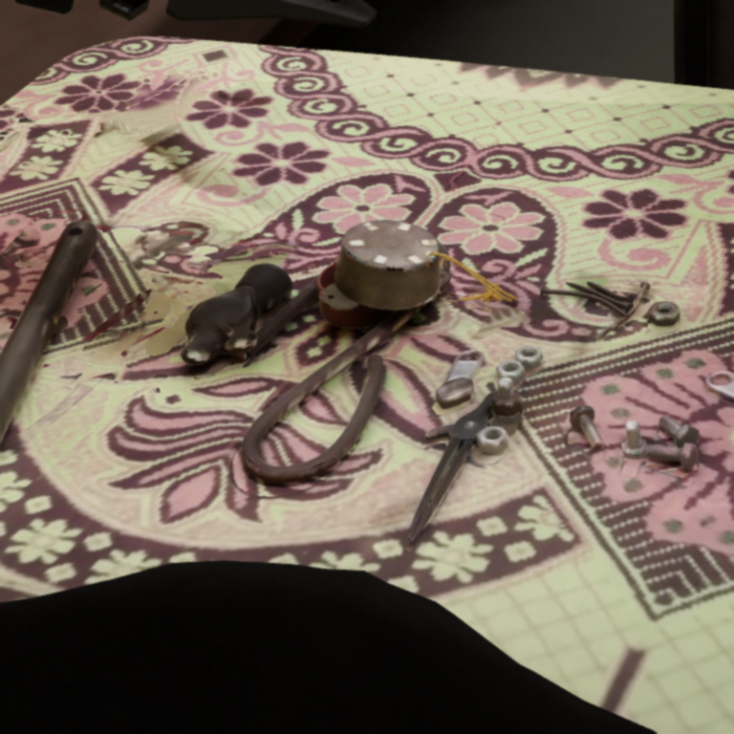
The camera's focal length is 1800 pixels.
how about the surface at (259, 553), is it farther than 410 mm from the camera
Answer: yes
how about the surface at (110, 336), is it farther than 660 mm from the camera
Answer: yes
how about the metal hardware at (450, 395), is it farther than 1000 mm from the camera
Answer: no
how about the grey bolt at (657, 451), is it farther than 500 mm from the camera
Answer: yes
how about the grey motor at (403, 254), is it farther than 1400 mm from the camera
Answer: no
how about the black divider compass at (478, 420), is it farther than 2000 mm from the camera
Answer: no
Could you tell me how far apart the grey motor at (403, 254) and the metal hardware at (450, 395) really are in millimetres?
Answer: 81
